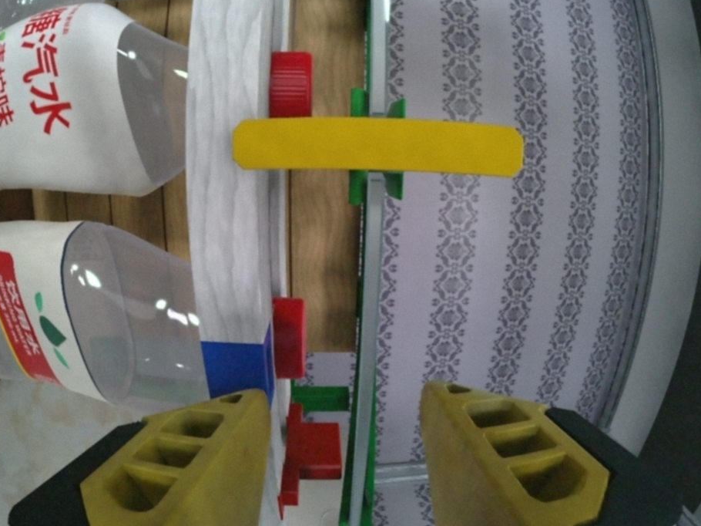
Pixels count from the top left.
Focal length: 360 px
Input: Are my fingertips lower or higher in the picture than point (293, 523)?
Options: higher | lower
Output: higher
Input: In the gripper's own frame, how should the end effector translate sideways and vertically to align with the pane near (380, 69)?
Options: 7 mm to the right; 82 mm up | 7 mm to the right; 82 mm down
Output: 7 mm to the right; 82 mm up
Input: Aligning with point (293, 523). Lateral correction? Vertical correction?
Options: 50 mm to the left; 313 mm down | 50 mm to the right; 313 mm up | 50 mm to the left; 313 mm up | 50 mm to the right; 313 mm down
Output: 50 mm to the left; 313 mm down
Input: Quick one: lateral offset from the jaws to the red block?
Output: 8 mm to the left
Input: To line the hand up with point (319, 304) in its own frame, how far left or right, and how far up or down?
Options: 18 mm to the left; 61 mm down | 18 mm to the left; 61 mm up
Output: 18 mm to the left; 61 mm down
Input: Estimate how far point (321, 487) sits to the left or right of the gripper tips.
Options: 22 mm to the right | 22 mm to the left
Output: 22 mm to the left
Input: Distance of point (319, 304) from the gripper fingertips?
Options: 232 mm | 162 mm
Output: 162 mm
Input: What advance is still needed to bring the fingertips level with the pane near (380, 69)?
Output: 13 mm
